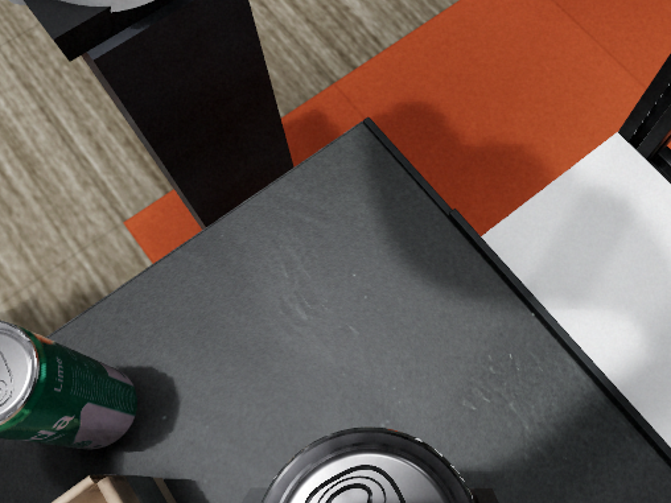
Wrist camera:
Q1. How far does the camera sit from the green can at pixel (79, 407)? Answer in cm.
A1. 34.3 centimeters

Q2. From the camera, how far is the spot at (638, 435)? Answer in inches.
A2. 15.5 inches

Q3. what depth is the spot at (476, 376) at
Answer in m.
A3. 0.415 meters

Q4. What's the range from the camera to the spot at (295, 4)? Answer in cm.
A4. 140.6 centimeters

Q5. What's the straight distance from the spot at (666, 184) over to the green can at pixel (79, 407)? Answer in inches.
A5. 16.5 inches

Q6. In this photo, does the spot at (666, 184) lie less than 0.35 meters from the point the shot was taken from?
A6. no

